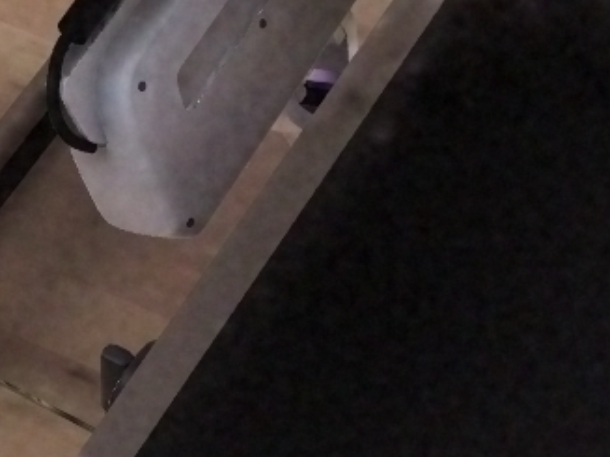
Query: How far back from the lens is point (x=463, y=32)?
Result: 84.1 cm.
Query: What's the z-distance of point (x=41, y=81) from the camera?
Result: Close to 106.8 cm.
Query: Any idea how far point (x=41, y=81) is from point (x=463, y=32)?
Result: 28.0 cm
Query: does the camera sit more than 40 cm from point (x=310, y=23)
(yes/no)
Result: yes
